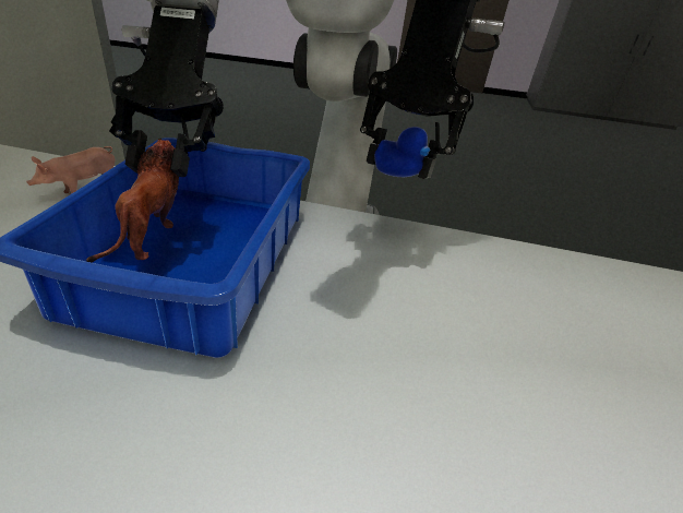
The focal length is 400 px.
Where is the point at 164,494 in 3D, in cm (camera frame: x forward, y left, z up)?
(22.8, 10.0, -13.3)

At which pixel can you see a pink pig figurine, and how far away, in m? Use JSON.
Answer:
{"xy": [100, 164], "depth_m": 0.462}

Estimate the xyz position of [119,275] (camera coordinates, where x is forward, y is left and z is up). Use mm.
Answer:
(258, 146, -12)

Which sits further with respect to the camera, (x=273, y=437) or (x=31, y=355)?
(x=31, y=355)

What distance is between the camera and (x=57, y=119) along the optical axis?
0.84 meters

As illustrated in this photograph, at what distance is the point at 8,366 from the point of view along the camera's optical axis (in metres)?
0.28

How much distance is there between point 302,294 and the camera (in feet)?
1.22

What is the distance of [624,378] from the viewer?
1.097 feet

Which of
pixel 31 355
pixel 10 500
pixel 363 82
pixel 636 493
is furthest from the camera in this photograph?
pixel 363 82

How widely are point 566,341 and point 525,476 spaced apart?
14.0cm

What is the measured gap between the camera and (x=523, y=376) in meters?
0.32

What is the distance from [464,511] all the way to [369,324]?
145 millimetres

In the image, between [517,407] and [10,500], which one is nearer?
[10,500]

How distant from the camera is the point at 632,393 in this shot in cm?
32.3

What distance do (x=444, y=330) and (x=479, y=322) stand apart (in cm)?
3.6

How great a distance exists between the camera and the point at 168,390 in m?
0.28

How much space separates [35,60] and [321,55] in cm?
57.7

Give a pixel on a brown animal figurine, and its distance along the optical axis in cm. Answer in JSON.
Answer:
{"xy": [158, 183], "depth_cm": 31.7}

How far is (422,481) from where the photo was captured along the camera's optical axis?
0.25 meters
